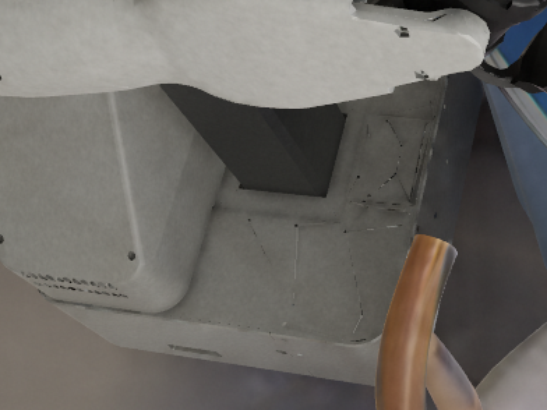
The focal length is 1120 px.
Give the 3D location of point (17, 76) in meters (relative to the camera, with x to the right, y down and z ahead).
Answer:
(-0.138, -0.070, 0.631)

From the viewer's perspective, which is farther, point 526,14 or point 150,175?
point 150,175

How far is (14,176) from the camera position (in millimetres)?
1385

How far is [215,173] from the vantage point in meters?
1.471

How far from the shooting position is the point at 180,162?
1.387 m

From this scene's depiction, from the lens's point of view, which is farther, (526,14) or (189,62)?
(189,62)

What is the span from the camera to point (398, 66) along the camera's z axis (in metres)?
0.531

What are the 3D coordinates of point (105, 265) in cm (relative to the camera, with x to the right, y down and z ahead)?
(-19.6, 7.2, 135.3)

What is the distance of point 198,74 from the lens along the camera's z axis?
59.3cm

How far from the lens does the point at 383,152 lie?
142.3cm

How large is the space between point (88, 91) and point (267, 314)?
0.777 meters

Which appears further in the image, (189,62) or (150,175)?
(150,175)

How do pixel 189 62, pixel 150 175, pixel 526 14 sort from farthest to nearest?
pixel 150 175 > pixel 189 62 > pixel 526 14

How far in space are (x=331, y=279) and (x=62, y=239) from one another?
32.5cm

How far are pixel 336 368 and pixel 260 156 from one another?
304mm

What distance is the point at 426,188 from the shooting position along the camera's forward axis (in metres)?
1.394

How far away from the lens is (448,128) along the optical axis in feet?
4.805

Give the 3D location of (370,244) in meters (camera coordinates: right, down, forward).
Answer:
(0.119, 0.049, 1.376)

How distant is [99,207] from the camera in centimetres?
134.3

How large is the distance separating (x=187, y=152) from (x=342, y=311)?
0.273 meters

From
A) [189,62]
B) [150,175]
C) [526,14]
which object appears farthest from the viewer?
[150,175]

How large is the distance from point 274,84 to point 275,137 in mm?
716

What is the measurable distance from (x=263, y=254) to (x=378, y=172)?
179 millimetres
